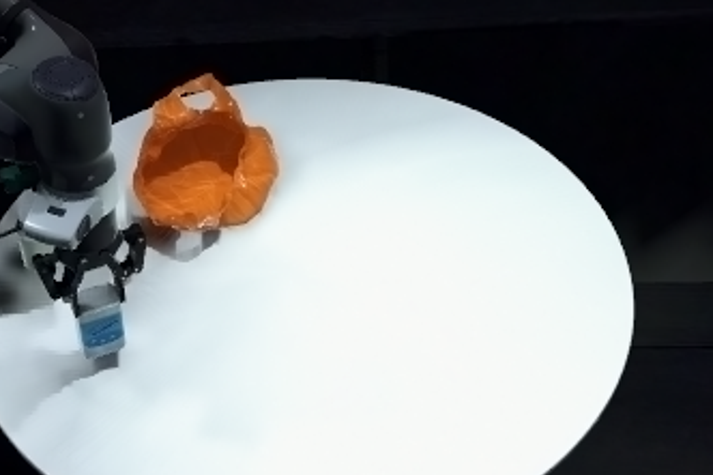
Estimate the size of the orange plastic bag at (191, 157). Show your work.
Real size ≈ 20.6 cm
Edges: (152, 116), (251, 219)
Apparent size = sqrt((251 - 152)^2 + (219 - 116)^2) = 143 px
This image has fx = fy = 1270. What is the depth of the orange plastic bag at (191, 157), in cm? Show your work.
Distance = focal length * real size / apparent size = 1270 * 20.6 / 143 = 183.0 cm
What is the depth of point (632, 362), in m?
2.930
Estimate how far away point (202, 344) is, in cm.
167.6
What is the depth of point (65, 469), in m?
1.550
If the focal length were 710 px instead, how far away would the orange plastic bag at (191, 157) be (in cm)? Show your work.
Distance = focal length * real size / apparent size = 710 * 20.6 / 143 = 102.3 cm
